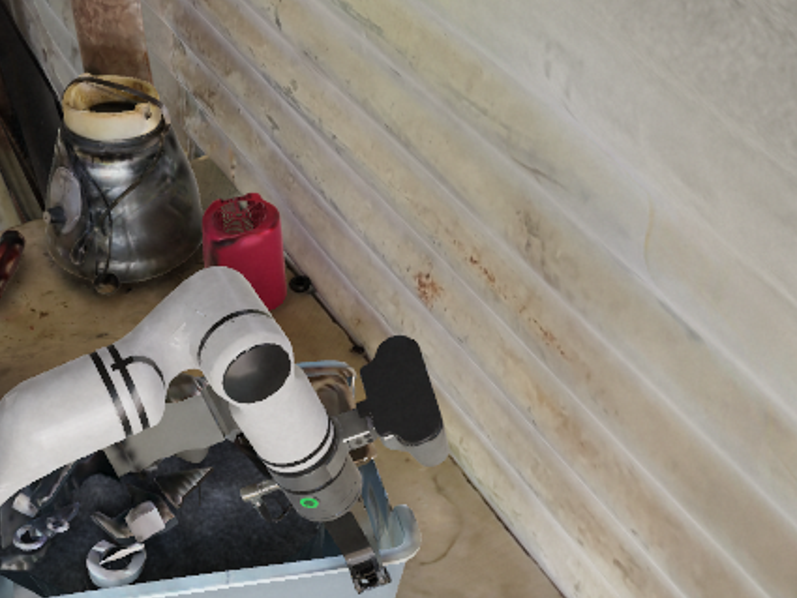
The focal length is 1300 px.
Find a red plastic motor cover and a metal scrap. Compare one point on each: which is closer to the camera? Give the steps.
Red plastic motor cover: pixel (240, 252), depth: about 143.0 cm
Metal scrap: pixel (141, 512), depth: about 108.3 cm
Compare the depths: 108.3 < 143.0
Closer to the camera: metal scrap
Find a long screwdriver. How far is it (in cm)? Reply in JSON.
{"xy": [2, 265], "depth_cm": 151.7}
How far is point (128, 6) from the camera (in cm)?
157.7
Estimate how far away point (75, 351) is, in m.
1.450
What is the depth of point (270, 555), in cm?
111.3
